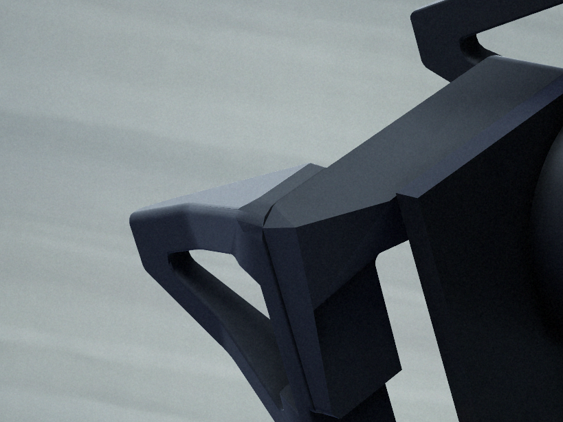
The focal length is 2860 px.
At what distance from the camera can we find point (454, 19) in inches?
25.75

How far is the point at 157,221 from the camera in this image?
603mm

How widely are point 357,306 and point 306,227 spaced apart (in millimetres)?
27

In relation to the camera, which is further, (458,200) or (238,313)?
(238,313)

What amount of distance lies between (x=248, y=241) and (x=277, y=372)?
0.161ft

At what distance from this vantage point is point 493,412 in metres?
0.555

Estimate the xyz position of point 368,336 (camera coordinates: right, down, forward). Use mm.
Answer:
(17, 25, 560)

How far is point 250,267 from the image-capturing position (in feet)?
1.816

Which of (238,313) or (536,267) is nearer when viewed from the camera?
(536,267)

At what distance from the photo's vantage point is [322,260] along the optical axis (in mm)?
541

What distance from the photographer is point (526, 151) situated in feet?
1.800

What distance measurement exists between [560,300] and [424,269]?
1.20 inches

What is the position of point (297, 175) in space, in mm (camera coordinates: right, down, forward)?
(3, -7, 552)

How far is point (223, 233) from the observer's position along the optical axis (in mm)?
564

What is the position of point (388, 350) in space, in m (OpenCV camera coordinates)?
(0.021, 0.028, 0.565)

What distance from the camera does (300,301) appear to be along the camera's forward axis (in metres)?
0.546

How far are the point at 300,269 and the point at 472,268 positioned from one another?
3.3 centimetres

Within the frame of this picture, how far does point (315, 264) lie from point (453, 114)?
0.149 ft

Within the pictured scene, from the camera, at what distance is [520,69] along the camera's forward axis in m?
0.568

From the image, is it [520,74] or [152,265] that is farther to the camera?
[152,265]

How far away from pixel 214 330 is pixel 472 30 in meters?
0.100
